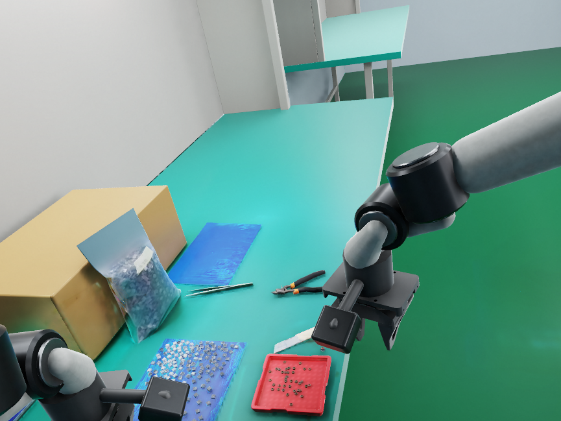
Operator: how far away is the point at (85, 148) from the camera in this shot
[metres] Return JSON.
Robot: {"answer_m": 1.17}
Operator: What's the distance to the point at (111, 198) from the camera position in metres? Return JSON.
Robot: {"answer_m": 0.97}
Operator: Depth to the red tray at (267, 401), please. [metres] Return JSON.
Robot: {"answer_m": 0.61}
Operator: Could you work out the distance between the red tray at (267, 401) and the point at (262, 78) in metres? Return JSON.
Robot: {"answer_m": 1.47}
